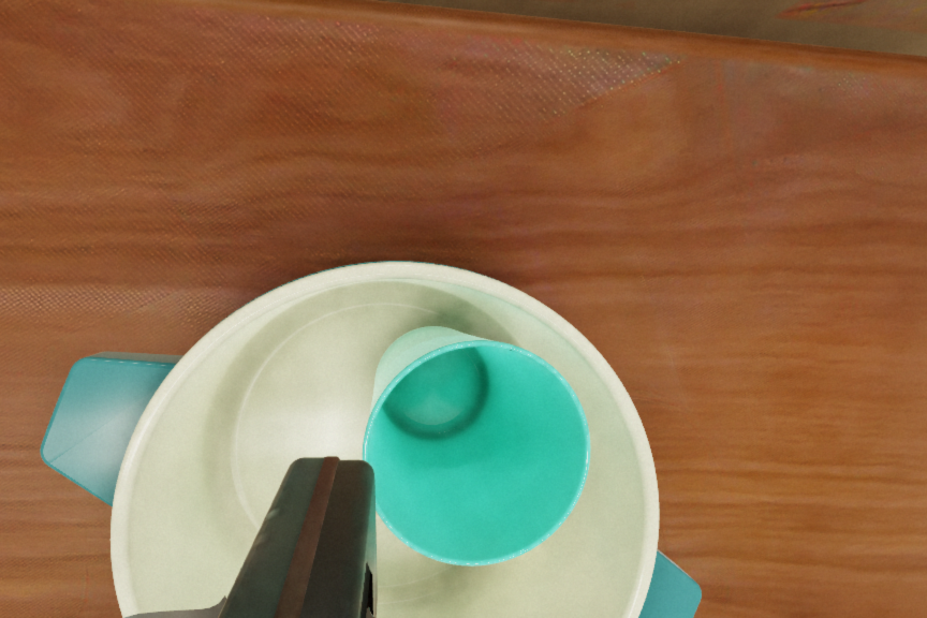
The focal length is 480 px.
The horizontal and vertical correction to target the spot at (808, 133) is 16 centimeters right and 8 centimeters up.
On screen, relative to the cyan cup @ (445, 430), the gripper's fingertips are lower.
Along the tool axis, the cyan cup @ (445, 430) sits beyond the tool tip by 9 centimeters.
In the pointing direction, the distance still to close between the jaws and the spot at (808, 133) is 11 centimeters.
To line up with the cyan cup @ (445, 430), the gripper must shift right.
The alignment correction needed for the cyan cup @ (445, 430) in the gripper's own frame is 3 centimeters right and 2 centimeters down.
